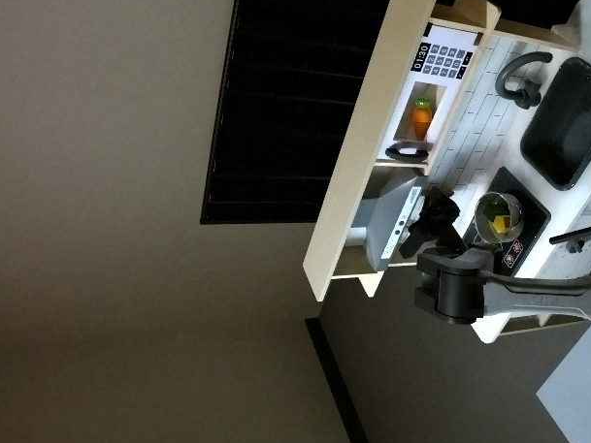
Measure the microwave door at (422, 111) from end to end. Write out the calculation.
Actual size ~ 25.7 cm
Endpoints: (404, 161), (455, 28)
Apparent size = sqrt((455 - 404)**2 + (161 - 28)**2) = 142 px
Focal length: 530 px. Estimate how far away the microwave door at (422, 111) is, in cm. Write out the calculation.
Depth = focal length * actual size / apparent size = 530 * 25.7 / 142 = 95.9 cm
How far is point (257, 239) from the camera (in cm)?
290.9
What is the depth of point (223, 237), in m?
2.809
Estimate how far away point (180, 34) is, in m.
2.070
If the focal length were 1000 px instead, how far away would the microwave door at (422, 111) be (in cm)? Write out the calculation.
Depth = focal length * actual size / apparent size = 1000 * 25.7 / 142 = 181.0 cm
